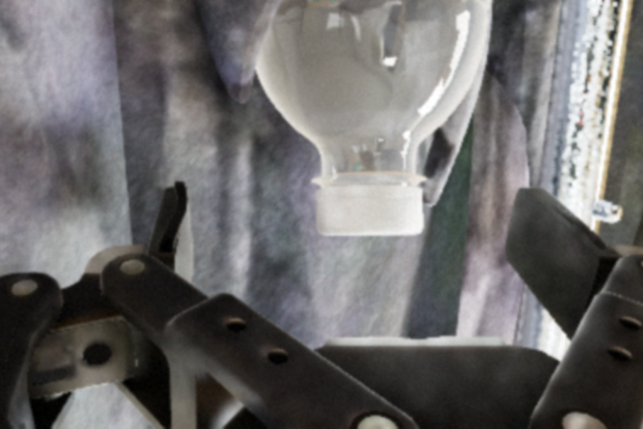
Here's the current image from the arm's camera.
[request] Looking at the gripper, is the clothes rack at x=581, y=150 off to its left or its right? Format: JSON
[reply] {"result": "right"}
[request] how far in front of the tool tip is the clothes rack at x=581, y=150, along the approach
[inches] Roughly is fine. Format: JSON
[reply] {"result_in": 2}
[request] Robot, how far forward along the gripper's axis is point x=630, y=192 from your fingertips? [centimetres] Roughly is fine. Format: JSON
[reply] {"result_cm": 16}
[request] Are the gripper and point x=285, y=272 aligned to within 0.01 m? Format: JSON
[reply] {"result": false}
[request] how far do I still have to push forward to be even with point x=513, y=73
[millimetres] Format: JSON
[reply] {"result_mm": 164}
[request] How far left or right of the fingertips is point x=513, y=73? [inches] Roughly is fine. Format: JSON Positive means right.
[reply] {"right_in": 5}
